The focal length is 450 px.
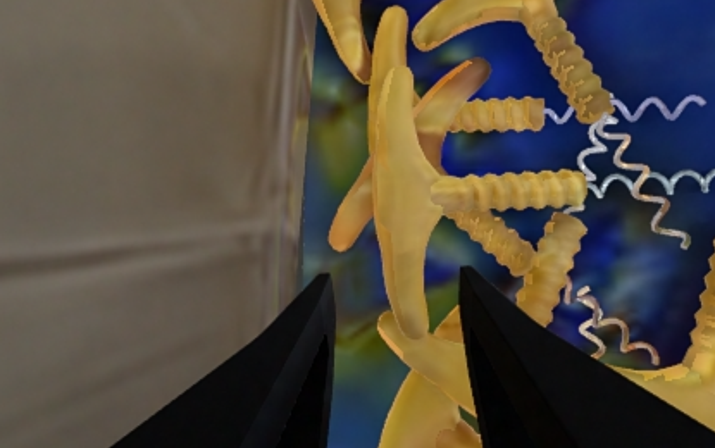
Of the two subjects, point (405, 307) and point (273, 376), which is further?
point (405, 307)

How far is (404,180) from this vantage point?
13.0 centimetres

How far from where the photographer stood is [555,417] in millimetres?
54

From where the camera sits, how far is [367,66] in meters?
0.167

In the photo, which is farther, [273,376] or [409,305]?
[409,305]

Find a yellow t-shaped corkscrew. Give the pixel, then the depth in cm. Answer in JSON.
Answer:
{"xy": [397, 204], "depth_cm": 13.1}

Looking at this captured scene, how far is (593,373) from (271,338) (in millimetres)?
50

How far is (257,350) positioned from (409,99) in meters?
0.088

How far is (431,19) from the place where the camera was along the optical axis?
15.0 centimetres

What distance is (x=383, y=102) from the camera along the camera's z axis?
0.438 ft

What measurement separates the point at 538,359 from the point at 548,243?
7.5cm

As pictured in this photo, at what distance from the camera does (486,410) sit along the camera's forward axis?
9.5cm

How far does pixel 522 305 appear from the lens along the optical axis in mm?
132

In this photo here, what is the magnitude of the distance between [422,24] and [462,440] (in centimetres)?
13.8

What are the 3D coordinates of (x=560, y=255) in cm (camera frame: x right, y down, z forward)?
(6.1, 0.8, 13.1)

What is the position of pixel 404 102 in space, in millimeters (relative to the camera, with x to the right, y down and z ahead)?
(15, -38, 132)

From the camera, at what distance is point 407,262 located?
13.1 cm

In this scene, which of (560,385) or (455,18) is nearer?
(560,385)
